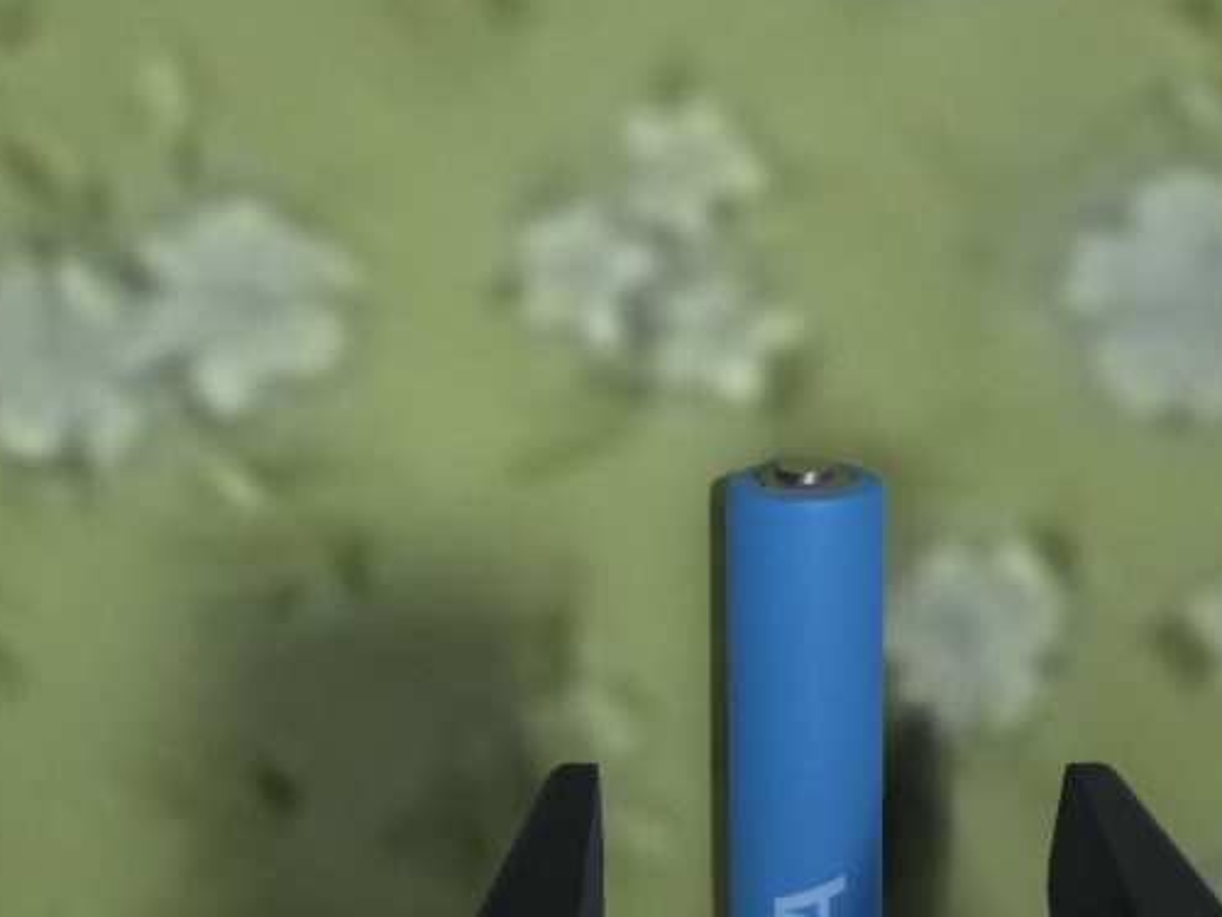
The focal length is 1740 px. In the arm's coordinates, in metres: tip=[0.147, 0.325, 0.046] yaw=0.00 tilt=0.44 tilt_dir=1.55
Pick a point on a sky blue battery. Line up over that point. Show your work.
Sky blue battery: pixel (824, 632)
Spot straight below the gripper: (811, 711)
Offset right in the image ≈ 0.002 m
Offset up in the image ≈ 0.008 m
Image right, in the arm's axes = (cos(yaw), sin(yaw)) = (cos(0.00), sin(0.00)) = (1.000, 0.000)
Image up, in the arm's axes = (-sin(yaw), cos(yaw)) = (0.000, 1.000)
Move = offset right * image right + offset up * image up = 0.002 * (1.000, 0.000) + 0.008 * (0.000, 1.000) = (0.002, 0.008) m
New position = tip + move = (0.147, 0.325) + (0.002, 0.008) = (0.149, 0.333) m
Distance to move = sqrt(0.002^2 + 0.008^2) = 0.008 m
Lined up to begin with (within 0.02 m)? 0.008 < 0.02, so yes
